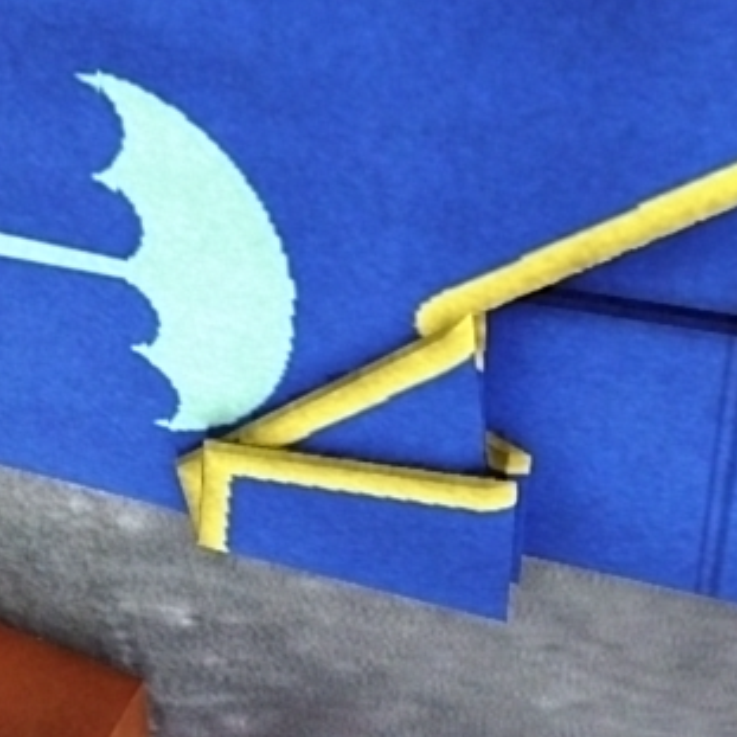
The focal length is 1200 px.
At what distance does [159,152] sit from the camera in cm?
24.2

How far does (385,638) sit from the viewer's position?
0.35m

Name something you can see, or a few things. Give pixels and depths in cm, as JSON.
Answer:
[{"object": "shirt", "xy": [122, 247], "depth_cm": 26.3}]

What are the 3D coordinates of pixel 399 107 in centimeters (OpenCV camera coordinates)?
(0.6, -4.7, 21.6)

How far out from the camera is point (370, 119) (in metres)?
0.22

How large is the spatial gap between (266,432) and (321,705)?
14.7 centimetres

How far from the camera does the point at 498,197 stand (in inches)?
8.66

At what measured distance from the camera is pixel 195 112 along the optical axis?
0.23m

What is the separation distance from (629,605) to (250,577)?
0.375ft

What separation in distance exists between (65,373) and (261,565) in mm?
90

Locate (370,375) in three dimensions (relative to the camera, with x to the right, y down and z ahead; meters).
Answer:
(0.000, 0.001, 0.256)

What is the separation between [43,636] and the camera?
0.43m

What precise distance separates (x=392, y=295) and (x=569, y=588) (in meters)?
0.11

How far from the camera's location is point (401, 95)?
0.21m

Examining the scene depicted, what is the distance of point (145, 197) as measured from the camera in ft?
0.82
